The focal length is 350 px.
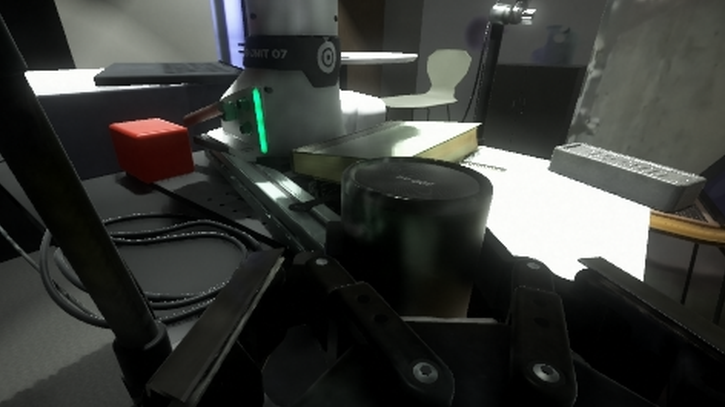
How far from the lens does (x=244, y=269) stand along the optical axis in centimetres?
10.7

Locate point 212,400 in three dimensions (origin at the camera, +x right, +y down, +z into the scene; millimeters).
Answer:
(-30, 39, 67)

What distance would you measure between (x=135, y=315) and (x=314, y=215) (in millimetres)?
165

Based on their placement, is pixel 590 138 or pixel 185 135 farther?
pixel 590 138

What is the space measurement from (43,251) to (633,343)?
408 mm

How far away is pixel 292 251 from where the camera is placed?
32.4 centimetres

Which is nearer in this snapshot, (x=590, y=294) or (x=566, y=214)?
(x=590, y=294)

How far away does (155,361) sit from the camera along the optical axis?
0.19m

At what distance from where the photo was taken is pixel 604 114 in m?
1.27

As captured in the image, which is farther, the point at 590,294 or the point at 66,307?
the point at 66,307

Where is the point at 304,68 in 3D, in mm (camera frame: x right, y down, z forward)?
(-69, -155, 417)

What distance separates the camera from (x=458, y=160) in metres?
0.44

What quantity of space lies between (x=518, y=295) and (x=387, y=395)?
0.05 m

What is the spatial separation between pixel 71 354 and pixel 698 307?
2.33 m

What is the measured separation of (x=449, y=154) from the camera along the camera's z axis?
0.42 metres

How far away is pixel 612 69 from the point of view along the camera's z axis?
1221 millimetres

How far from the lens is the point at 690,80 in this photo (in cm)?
112.1
